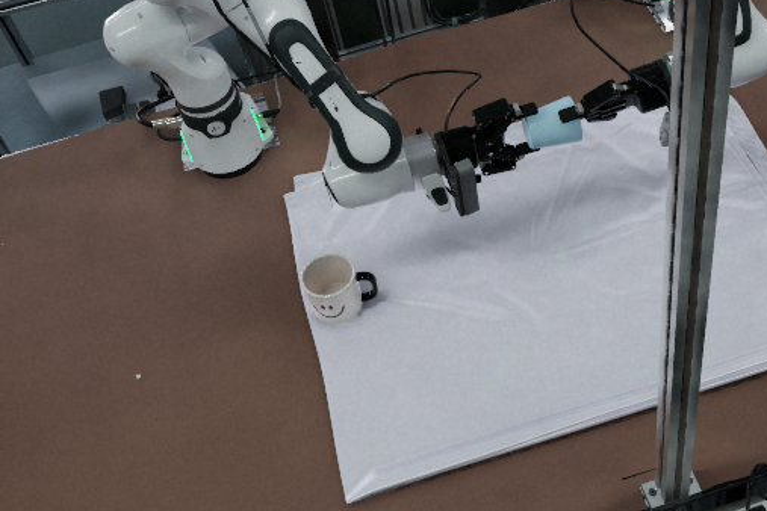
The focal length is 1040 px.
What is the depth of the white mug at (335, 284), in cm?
182.4
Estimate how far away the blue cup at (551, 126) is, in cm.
170.0
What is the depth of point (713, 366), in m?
1.680
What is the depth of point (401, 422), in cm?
168.0
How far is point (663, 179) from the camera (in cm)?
195.5
